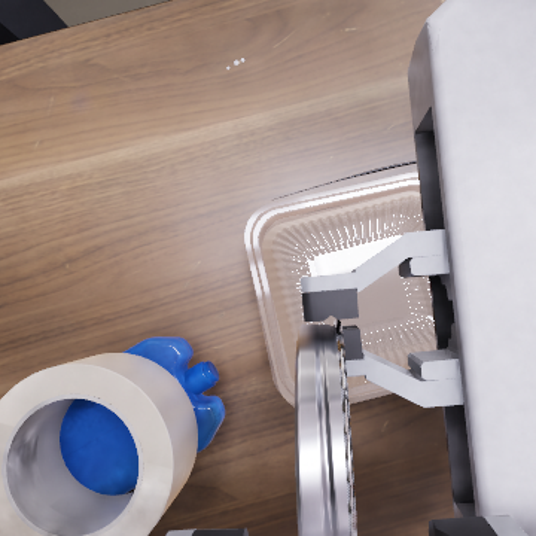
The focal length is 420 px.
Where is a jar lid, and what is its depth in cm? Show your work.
Location: (316, 423)
Opposite edges: (294, 430), (351, 427)
Span in pixels = sqrt((351 - 294)^2 + (430 - 427)^2) = 57 px
Physical span: about 1.4 cm
Depth = focal length * physical span / span in pixels = 420 * 1.4 / 57 = 10.3 cm
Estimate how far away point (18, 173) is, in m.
0.331
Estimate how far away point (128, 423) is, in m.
0.242
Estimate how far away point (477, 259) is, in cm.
12.4
